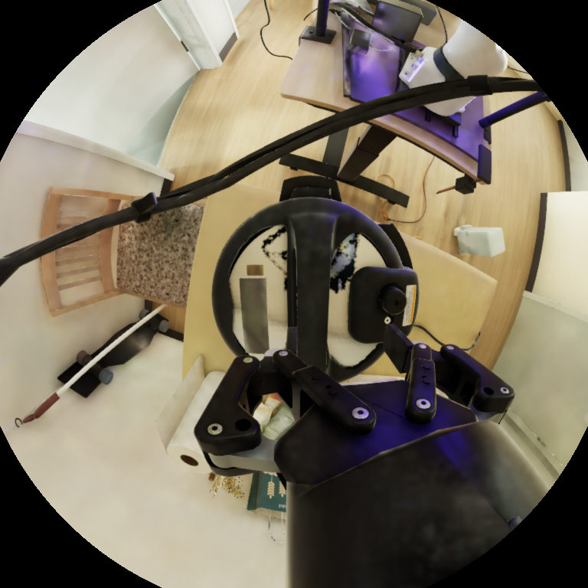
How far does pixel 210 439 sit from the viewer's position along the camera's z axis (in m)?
0.059

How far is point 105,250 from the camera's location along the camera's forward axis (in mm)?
712

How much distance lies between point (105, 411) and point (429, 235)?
1937 millimetres

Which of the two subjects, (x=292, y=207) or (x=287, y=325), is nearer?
(x=292, y=207)

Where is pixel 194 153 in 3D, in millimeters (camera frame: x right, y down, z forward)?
(-621, -873, 1091)

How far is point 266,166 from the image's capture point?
44.02 inches

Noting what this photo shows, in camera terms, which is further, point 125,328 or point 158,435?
point 125,328

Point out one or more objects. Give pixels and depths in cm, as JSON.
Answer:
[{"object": "long white pole", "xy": [100, 356], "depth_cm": 62.6}, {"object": "pale box", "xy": [467, 237], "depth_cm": 105.0}]

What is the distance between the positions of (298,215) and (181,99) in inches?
65.37

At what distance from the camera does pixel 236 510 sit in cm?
44.7

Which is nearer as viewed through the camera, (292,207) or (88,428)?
(292,207)

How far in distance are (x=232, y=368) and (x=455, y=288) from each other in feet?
2.132

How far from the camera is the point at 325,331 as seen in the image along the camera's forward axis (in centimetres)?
20.9

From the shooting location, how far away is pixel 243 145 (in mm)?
1083

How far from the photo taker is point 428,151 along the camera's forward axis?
1.356ft

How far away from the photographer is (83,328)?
2.305 feet

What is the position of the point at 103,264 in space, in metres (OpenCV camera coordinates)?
(-0.835, -0.129, 0.717)

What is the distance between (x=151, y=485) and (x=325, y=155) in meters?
1.626
